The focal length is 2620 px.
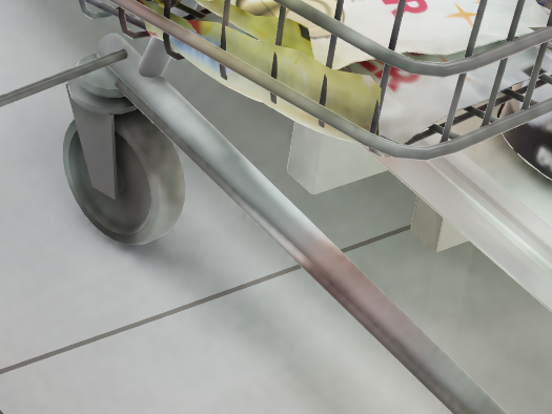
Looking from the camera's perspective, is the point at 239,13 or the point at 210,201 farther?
the point at 210,201

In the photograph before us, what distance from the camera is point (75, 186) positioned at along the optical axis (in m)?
1.778

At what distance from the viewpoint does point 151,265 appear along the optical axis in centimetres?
176.1

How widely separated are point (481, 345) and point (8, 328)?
31.2 cm

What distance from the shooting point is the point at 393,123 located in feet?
3.361

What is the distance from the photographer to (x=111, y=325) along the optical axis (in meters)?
1.705

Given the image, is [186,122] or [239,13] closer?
[239,13]

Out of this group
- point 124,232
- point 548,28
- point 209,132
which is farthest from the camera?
point 124,232

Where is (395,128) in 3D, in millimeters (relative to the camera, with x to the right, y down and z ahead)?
(47, -31, 1023)

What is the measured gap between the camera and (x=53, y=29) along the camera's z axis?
6.489ft

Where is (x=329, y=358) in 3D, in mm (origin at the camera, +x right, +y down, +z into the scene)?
(35, 99, 1705)

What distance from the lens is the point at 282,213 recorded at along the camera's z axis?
1.591 metres

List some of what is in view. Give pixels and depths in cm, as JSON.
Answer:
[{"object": "shopping cart", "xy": [113, 161], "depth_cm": 172.9}]

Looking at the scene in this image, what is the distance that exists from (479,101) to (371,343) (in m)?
0.702

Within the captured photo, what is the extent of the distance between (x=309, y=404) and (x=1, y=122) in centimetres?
35.3

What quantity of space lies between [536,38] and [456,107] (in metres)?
0.040

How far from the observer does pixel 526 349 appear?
1.739 meters

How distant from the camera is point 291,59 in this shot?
1.014 m
